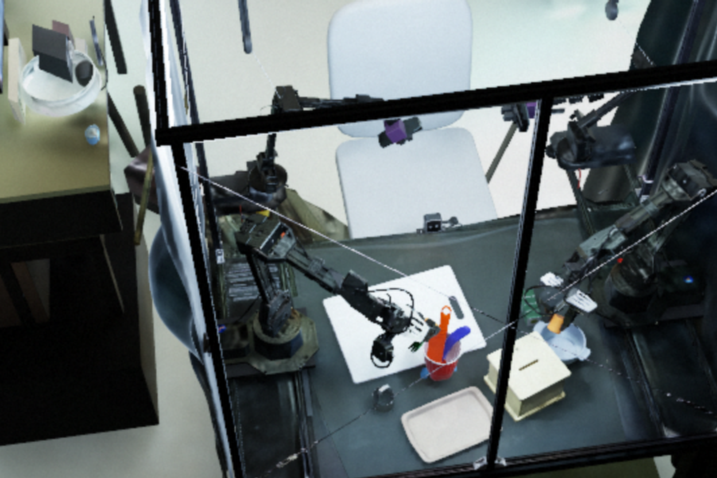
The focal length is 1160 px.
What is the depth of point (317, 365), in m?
3.014
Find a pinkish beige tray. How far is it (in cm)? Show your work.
Pixel: (457, 414)
Edge pixels: (440, 398), (461, 449)
Size in the image = √((461 - 440)² + (449 - 398)²) = 55 px
Actual size ≈ 14.3 cm
Distance from the camera = focal length × actual size / size in the image = 1160 × 14.3 / 55 = 301.6 cm
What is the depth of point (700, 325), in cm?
305.0
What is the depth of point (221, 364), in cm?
228.4
